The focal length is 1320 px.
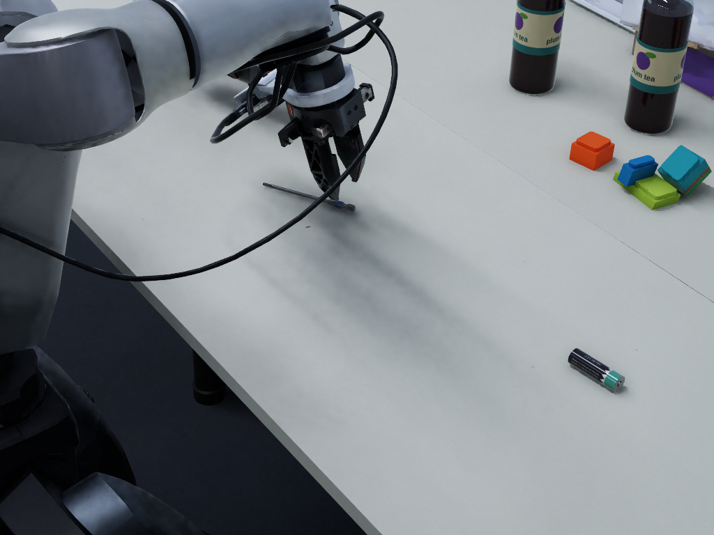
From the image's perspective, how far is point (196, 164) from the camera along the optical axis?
4.375 ft

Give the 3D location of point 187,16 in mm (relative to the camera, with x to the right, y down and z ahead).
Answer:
(-109, -162, 850)

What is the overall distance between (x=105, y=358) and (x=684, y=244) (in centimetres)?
129.3

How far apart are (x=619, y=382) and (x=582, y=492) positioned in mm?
123

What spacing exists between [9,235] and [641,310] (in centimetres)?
55.1

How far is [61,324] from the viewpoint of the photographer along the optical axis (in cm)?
235.6

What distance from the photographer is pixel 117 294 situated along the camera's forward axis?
7.987 ft

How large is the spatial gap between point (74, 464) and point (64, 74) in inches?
16.45

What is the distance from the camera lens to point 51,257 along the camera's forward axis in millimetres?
952

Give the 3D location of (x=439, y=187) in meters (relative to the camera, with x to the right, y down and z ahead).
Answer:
(0.082, -0.079, 1.309)

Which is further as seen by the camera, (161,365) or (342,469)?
(161,365)

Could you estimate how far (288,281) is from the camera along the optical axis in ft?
3.852

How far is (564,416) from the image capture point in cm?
103.8

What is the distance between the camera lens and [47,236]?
3.080 ft

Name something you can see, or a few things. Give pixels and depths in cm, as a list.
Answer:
- bottle [652,70]: 136.3 cm
- orange block [594,152]: 133.6 cm
- toy block [647,184]: 129.8 cm

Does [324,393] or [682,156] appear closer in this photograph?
[324,393]

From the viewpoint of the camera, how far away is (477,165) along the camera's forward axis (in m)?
1.346

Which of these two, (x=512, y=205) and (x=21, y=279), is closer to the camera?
(x=21, y=279)
